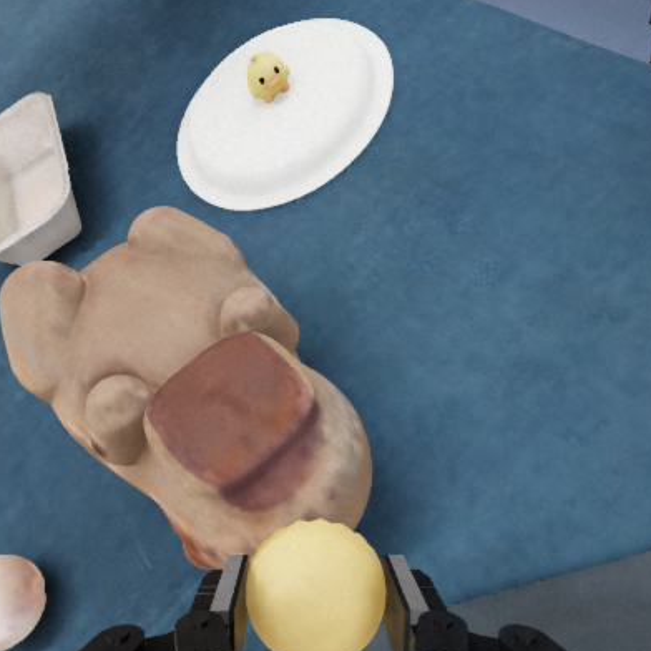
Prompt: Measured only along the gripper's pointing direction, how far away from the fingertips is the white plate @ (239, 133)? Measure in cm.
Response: Still 28.0 cm.

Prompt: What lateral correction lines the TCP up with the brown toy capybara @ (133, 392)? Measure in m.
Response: 0.078 m to the left, approximately.

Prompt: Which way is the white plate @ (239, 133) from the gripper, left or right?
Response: Left.

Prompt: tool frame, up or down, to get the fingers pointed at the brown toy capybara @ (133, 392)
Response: Go up.

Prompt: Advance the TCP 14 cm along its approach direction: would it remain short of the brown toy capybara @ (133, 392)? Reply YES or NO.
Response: NO

